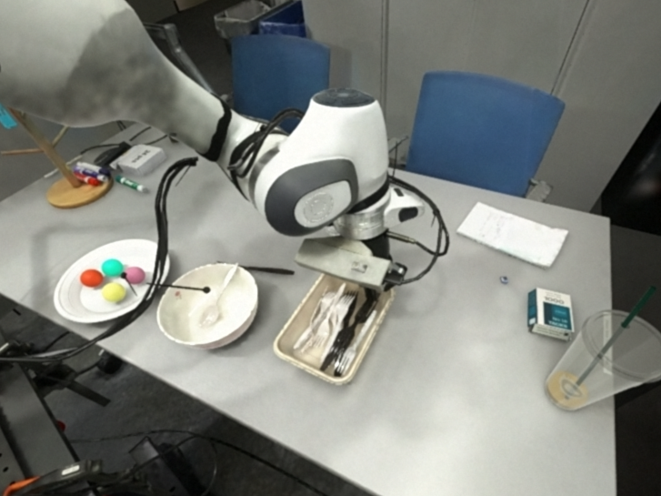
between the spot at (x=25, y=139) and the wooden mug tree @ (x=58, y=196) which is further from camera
the spot at (x=25, y=139)
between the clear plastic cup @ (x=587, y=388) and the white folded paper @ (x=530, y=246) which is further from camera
the white folded paper
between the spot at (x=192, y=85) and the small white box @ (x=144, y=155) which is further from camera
the small white box @ (x=144, y=155)
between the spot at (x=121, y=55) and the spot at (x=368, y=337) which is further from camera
the spot at (x=368, y=337)
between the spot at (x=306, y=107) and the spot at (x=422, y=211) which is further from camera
the spot at (x=306, y=107)
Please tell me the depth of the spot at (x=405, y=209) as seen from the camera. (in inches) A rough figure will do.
18in
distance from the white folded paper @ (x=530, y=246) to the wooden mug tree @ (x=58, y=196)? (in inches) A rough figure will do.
49in
